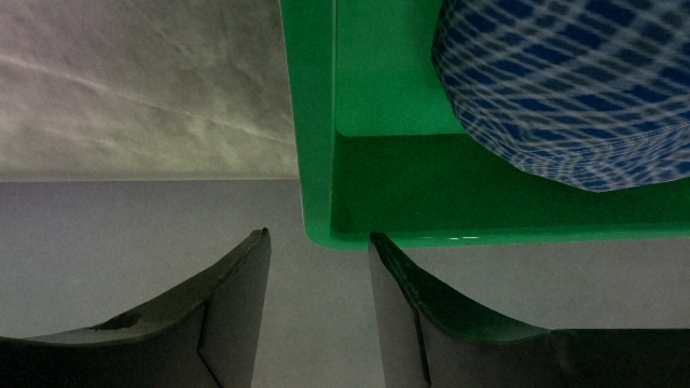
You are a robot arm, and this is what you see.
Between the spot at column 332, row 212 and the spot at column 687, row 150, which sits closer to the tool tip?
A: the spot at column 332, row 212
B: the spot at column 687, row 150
A

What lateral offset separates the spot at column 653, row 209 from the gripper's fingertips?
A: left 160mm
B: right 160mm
B

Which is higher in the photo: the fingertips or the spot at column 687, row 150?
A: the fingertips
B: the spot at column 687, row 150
B

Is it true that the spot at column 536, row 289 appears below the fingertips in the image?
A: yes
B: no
A

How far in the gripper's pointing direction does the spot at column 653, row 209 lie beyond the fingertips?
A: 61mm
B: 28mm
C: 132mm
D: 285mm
B

